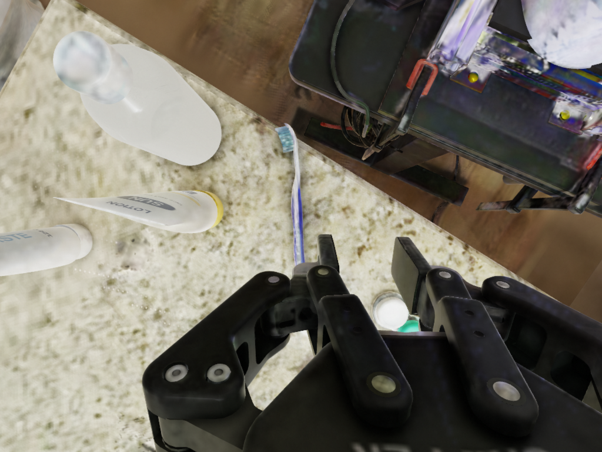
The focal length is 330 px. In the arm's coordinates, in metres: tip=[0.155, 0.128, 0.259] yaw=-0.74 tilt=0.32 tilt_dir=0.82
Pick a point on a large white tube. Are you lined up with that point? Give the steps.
Large white tube: at (190, 205)
Going straight down, the gripper lands at: (333, 230)
Error right in the image ≈ -0.112 m
Error up in the image ≈ 0.023 m
Image right, in the arm's axes = (cos(yaw), sin(yaw)) = (cos(-0.74), sin(-0.74)) = (0.738, -0.674)
Image up, in the arm's axes = (-sin(yaw), cos(yaw)) = (0.674, 0.738)
Move = error right · image right + error up · image up = -0.112 · (0.738, -0.674) + 0.023 · (0.674, 0.738) = (-0.067, 0.092) m
Target = tip + move = (0.155, 0.128) + (-0.067, 0.092) = (0.088, 0.220) m
Length of the move = √((-0.067)² + 0.092²) = 0.114 m
Lined up (within 0.02 m)? 0.114 ≥ 0.02, so no
